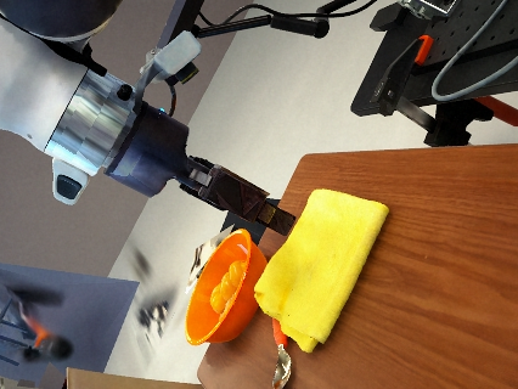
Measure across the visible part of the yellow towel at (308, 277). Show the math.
Physical span ≈ 15.6 cm
Edges: (281, 330), (353, 195)
Apparent span = √((353 − 281)² + (330 − 195)²) = 153 px
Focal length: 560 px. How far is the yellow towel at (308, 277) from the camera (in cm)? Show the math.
Distance = focal length × physical span / apparent span = 560 × 15.6 / 153 = 57.1 cm
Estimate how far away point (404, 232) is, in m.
0.504
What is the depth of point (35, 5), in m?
0.362
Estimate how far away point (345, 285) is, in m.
0.524
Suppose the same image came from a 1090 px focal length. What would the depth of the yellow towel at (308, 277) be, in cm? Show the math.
Distance = focal length × physical span / apparent span = 1090 × 15.6 / 153 = 111.1 cm
